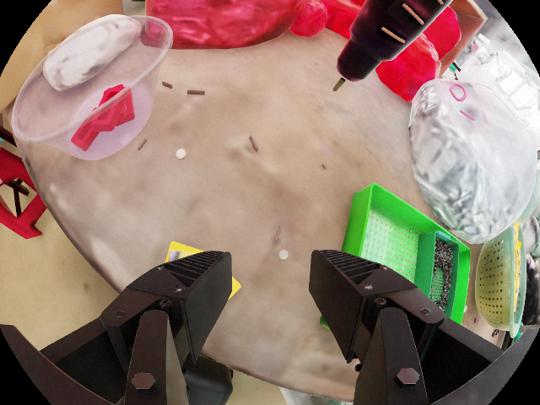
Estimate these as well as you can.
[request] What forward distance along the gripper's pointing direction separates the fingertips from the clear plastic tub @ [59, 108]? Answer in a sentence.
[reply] In the pointing direction, the distance still to close between the jaws and the clear plastic tub @ [59, 108] is 1.2cm.
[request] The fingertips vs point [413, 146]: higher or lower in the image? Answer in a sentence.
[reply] In the image, the fingertips appear lower than point [413, 146].
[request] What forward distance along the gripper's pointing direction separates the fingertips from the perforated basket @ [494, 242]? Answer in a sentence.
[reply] In the pointing direction, the distance still to close between the jaws and the perforated basket is 8.9cm.
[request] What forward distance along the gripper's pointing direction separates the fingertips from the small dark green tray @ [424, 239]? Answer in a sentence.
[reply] In the pointing direction, the distance still to close between the jaws and the small dark green tray @ [424, 239] is 8.2cm.
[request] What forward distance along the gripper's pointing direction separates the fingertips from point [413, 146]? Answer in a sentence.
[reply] In the pointing direction, the distance still to close between the jaws and point [413, 146] is 14.5cm.
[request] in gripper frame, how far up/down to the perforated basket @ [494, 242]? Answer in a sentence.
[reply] The gripper's vertical error to the perforated basket @ [494, 242], expressed in its own frame, is 3.8cm down.
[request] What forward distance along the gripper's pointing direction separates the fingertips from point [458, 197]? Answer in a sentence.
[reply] In the pointing direction, the distance still to close between the jaws and point [458, 197] is 7.7cm.
